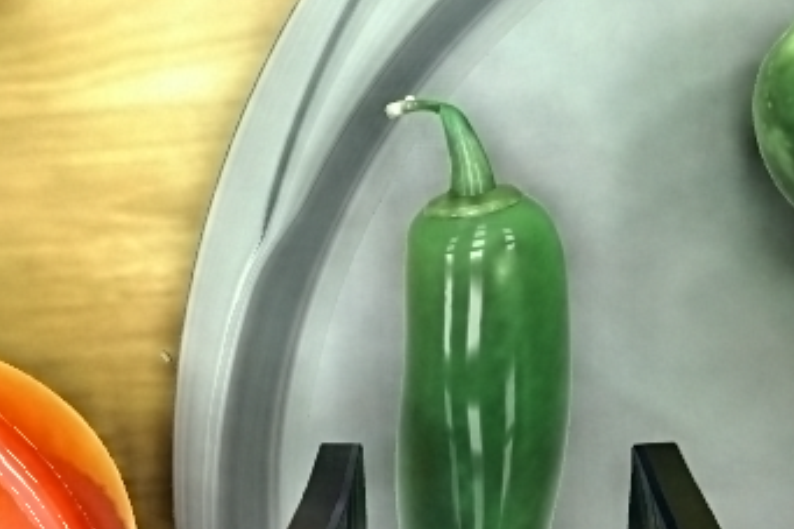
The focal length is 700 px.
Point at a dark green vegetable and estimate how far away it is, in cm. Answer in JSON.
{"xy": [494, 280], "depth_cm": 11.5}
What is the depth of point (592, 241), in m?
0.146
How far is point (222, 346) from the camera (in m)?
0.138
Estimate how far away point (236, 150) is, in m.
0.133
